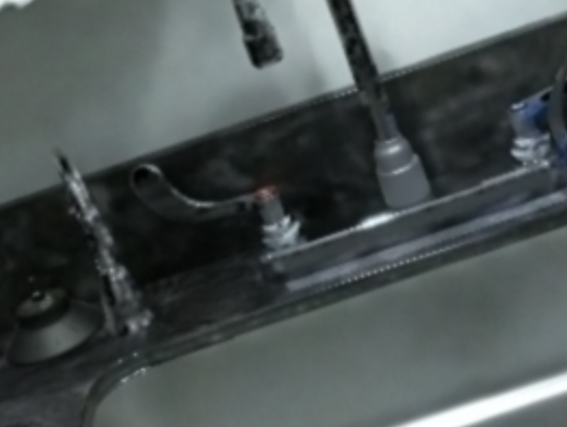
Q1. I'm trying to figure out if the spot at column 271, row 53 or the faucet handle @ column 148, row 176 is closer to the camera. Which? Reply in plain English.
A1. The spot at column 271, row 53 is nearer.

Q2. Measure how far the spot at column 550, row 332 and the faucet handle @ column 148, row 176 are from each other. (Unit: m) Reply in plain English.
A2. Somewhere around 0.328 metres.

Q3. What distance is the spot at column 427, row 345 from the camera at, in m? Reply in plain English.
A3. Approximately 1.190 metres.

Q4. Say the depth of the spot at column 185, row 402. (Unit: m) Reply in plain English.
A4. Depth: 1.206 metres.

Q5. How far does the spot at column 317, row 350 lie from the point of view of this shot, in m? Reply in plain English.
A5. 1.191 metres or so.

